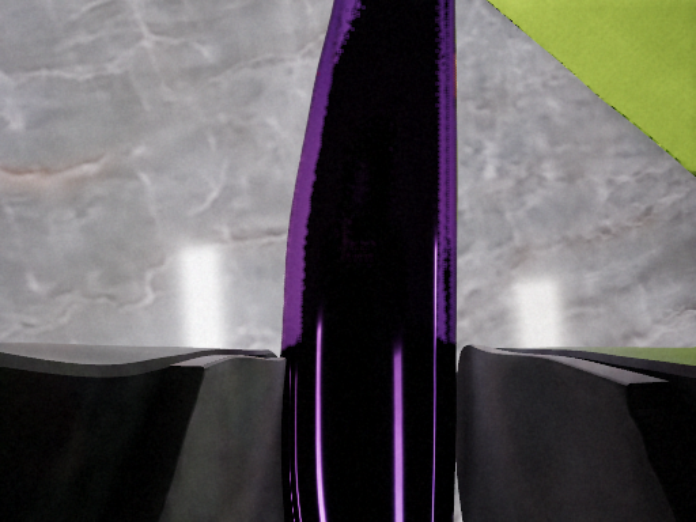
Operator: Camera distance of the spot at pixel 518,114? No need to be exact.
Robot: Roughly 20 centimeters from the viewpoint.
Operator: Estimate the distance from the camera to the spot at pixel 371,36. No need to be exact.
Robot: Depth: 8 centimeters.
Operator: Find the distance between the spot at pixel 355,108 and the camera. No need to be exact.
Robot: Estimated at 8 centimeters.
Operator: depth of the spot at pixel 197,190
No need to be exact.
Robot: Approximately 20 centimeters.
